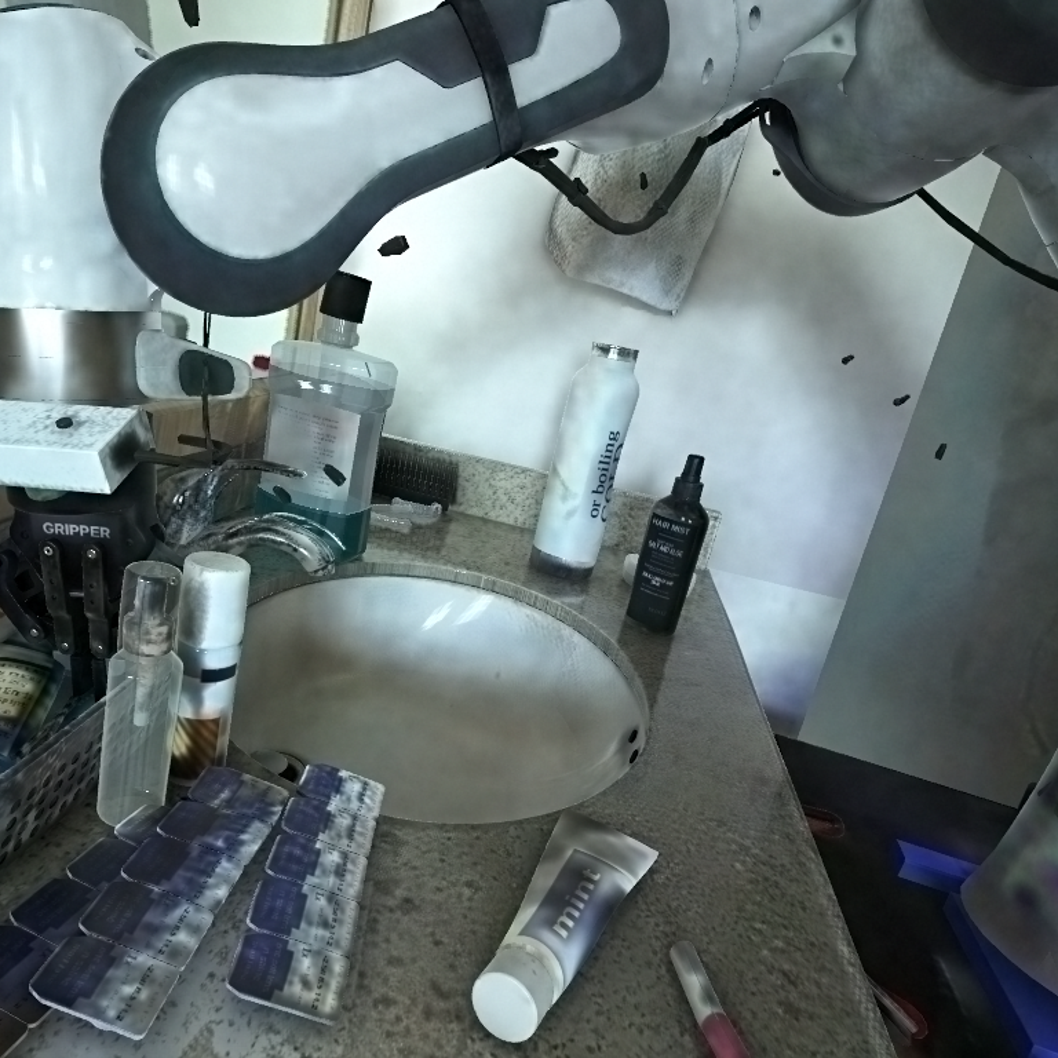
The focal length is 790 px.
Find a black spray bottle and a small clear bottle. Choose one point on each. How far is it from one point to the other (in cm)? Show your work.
Black spray bottle: at (668, 591), depth: about 74.8 cm
Small clear bottle: at (143, 761), depth: about 37.6 cm
Offset across the image: about 36.0 cm
Depth offset = 74.8 - 37.6 = 37.2 cm
Distance = sqrt(offset across the image^2 + depth offset^2) = sqrt(36.0^2 + 37.2^2) = 51.8 cm
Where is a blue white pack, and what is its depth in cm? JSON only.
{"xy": [307, 947], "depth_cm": 32.1}
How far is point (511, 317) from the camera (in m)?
1.007
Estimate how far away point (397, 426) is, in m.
1.074
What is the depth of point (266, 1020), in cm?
30.3
